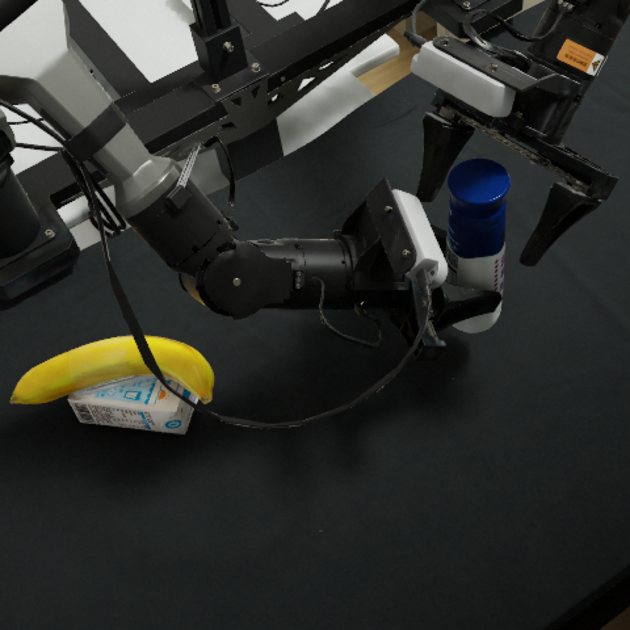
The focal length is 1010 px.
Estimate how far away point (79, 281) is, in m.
1.059
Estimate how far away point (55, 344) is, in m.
1.012
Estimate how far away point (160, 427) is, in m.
0.915
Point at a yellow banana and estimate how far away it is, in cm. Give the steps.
Pixel: (53, 385)
Edges: (72, 350), (82, 389)
Span in the image = √((82 − 72)² + (389 − 350)²) = 40 px
Physical span ≈ 3.7 cm
Depth = focal length × physical span ÷ span in the image = 1010 × 3.7 ÷ 40 = 93.4 cm
